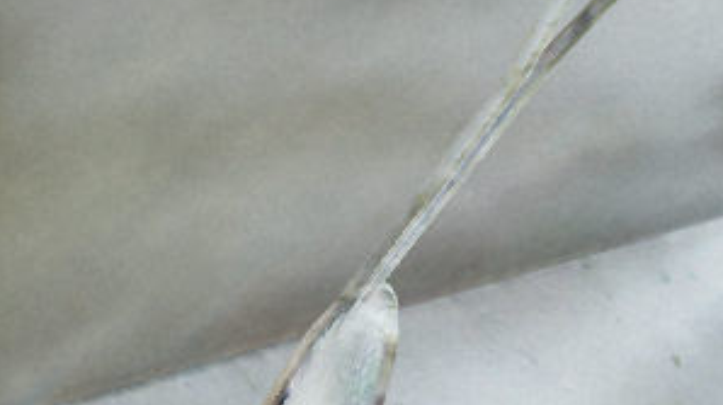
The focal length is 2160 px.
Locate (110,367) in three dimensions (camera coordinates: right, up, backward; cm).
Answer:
(-4.1, -2.7, -35.2)

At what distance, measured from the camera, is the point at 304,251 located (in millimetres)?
369

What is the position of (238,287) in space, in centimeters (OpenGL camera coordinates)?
(-2.1, -1.4, -36.2)

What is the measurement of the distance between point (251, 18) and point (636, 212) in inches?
7.77

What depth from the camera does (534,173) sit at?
0.42 meters

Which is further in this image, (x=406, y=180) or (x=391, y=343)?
(x=406, y=180)

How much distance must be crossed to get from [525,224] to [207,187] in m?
0.12

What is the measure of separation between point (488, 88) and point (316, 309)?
5.4 centimetres

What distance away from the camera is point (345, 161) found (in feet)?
1.16

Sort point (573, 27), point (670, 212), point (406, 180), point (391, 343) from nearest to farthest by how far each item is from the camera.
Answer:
1. point (573, 27)
2. point (391, 343)
3. point (406, 180)
4. point (670, 212)

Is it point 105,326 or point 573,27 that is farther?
point 105,326

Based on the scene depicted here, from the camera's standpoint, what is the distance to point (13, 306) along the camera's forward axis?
0.31m

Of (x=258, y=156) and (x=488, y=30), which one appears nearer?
(x=258, y=156)

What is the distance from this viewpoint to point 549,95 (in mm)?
391

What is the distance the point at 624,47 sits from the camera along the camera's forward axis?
1.307 ft

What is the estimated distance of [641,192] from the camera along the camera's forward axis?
1.539 ft

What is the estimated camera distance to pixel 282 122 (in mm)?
327

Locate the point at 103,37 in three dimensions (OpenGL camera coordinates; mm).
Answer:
(-33, 21, -275)

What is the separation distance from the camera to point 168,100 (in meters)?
0.30

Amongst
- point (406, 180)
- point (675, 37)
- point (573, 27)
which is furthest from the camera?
point (675, 37)

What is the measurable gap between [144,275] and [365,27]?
0.05m
